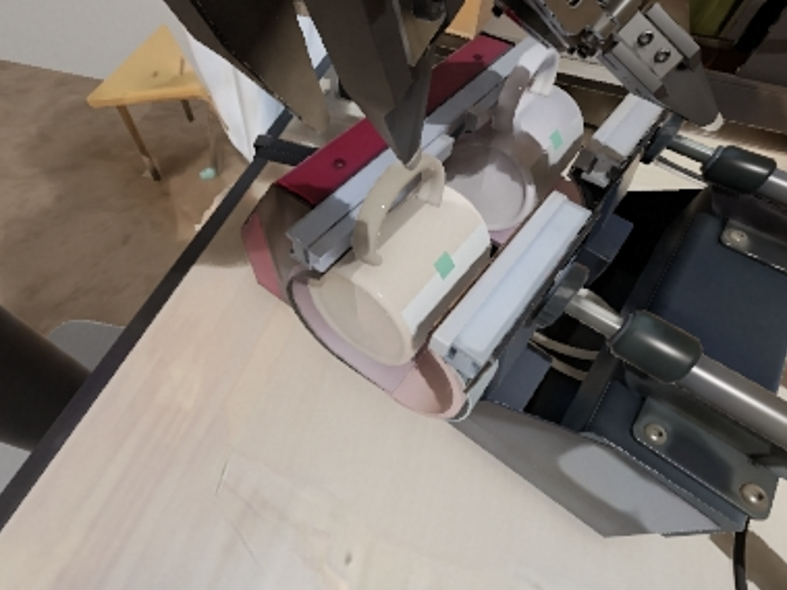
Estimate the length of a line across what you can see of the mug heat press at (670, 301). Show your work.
Real span ≈ 24.3 cm
Opposite edges: (562, 506), (751, 151)
Span in the image = √((751 − 562)² + (506 − 151)²) = 402 px
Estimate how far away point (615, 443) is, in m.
0.187
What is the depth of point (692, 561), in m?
0.261
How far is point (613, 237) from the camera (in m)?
0.323
